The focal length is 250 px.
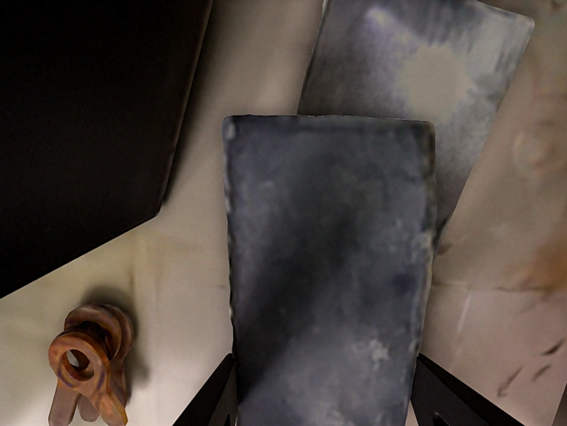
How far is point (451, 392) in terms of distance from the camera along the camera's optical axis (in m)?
0.062

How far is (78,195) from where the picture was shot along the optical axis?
1.82 inches

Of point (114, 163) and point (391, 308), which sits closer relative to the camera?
point (114, 163)

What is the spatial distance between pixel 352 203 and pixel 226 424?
69mm

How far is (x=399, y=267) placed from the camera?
0.235ft

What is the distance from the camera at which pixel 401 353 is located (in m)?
0.077

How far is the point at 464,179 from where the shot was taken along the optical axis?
83 millimetres

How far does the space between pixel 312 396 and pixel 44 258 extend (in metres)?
0.080

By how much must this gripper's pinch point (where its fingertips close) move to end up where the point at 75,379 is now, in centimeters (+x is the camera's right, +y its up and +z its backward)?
(-8.9, -1.0, -1.0)

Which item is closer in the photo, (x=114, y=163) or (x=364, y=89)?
(x=114, y=163)

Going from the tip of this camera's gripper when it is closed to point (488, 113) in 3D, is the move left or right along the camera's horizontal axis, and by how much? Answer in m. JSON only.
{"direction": "right", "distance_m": 0.050}

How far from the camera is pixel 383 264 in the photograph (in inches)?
2.82

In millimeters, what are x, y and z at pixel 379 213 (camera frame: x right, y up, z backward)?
(26, 0, -69)

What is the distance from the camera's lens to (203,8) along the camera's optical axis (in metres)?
0.068

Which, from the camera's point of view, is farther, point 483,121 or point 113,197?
point 483,121

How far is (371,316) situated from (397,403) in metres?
0.033

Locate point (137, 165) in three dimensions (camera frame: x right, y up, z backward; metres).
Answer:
(-0.036, 0.012, -0.062)

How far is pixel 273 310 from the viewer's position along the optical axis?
7.4 cm

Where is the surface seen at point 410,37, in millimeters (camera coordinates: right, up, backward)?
(36, 50, -73)

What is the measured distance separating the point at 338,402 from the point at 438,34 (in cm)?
11.5

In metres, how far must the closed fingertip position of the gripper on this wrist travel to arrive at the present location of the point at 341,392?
0.008

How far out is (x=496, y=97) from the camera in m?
0.077

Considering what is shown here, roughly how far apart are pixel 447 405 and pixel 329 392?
0.032 meters

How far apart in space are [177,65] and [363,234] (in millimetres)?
66
